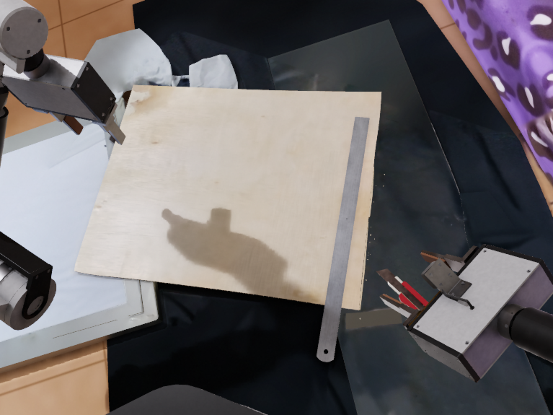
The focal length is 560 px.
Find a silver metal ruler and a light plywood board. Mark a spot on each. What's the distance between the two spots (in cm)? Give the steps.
Silver metal ruler: at (354, 175), depth ≈ 97.2 cm
Light plywood board: at (233, 192), depth ≈ 100.3 cm
Gap in the image plane ≈ 21.3 cm
Depth gap = 100.3 − 97.2 = 3.1 cm
Total distance = √(gap in the image plane² + depth gap²) = √(21.3² + 3.1²) = 21.5 cm
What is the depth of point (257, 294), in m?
0.918
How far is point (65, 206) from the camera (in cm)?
107.5
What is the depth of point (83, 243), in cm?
102.9
